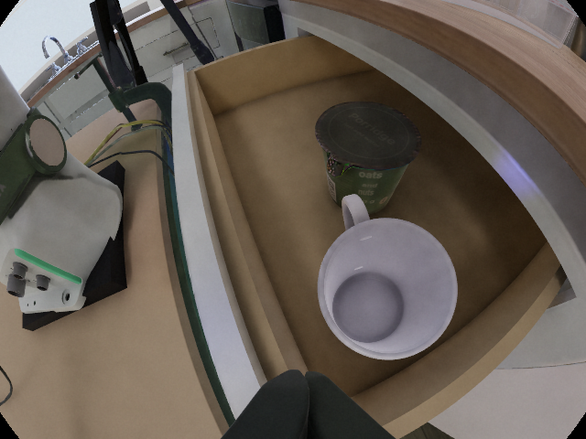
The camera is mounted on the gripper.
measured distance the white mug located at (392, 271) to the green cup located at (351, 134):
5 in
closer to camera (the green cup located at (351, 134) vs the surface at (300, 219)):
the green cup located at (351, 134)
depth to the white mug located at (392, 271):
7 in
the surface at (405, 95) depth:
14 in
